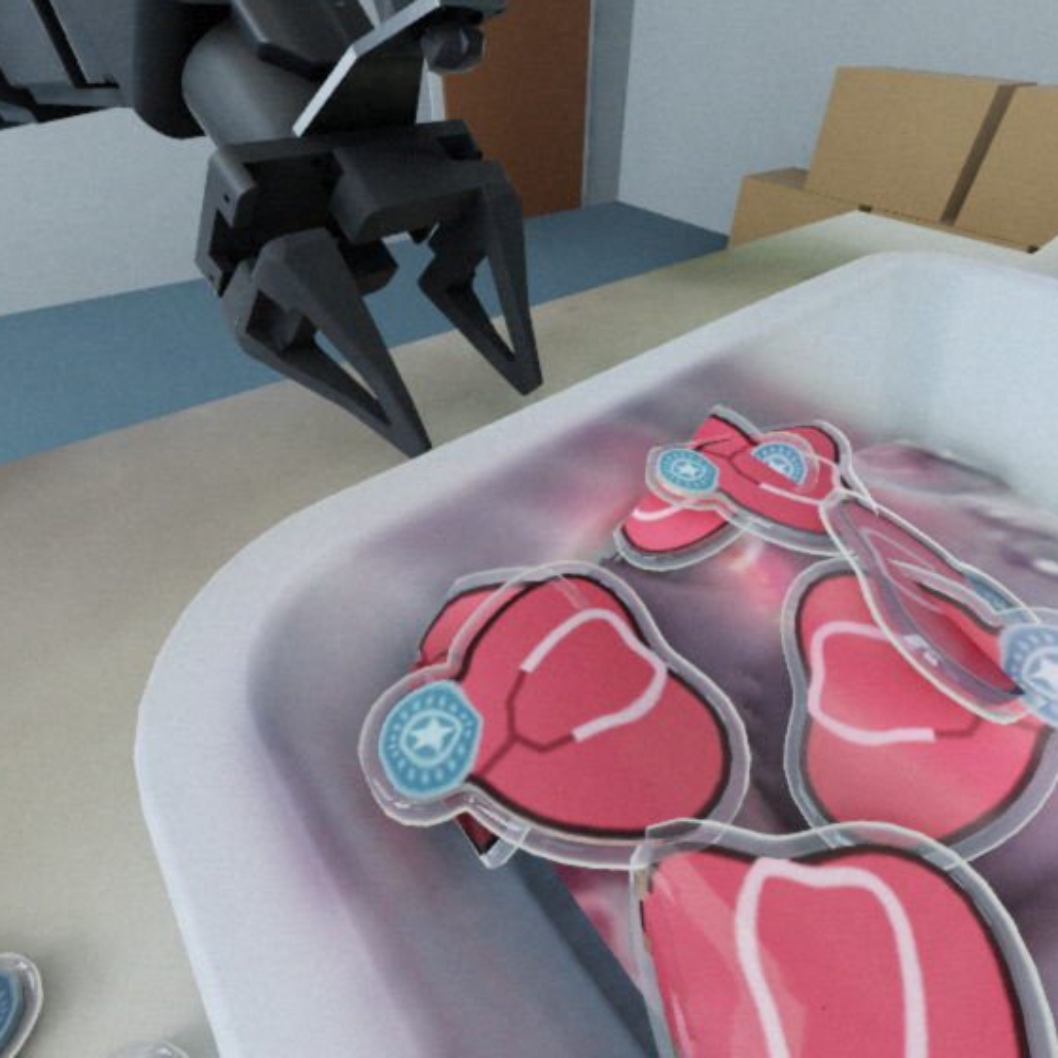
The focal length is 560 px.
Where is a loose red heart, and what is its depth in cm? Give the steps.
Pixel: (597, 758)
Edges: (452, 639), (654, 861)
Span in the image = √((654 - 452)² + (861 - 639)²) = 300 px
True span ≈ 4.7 cm
Depth = focal length · true span / span in the image = 560 · 4.7 / 300 = 8.8 cm
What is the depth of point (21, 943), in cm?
12.4
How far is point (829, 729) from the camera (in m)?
0.106
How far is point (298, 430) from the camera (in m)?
0.274
